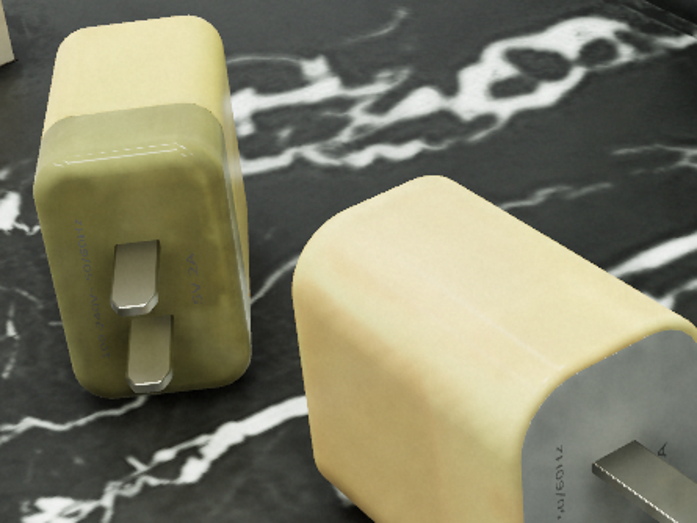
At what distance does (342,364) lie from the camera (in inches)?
8.01

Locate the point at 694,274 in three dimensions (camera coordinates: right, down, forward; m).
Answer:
(0.052, 0.002, 0.264)

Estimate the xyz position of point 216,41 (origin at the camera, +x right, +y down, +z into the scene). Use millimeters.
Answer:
(-20, -34, 261)

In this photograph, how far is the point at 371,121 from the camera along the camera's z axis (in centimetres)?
31.4

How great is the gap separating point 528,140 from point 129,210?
0.10 meters

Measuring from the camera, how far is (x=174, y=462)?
0.24 m

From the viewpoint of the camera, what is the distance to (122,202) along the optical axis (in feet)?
0.76

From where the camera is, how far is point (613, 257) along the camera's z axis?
0.27 m

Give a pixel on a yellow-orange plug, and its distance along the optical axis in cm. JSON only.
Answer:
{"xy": [465, 395], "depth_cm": 18.3}

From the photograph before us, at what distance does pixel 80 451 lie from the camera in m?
0.24

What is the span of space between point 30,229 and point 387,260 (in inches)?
4.48

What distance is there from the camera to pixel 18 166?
314mm

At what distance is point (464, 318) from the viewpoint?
0.19 metres

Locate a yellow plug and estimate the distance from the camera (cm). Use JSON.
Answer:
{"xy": [166, 210], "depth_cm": 23.2}

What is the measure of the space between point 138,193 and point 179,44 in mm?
34
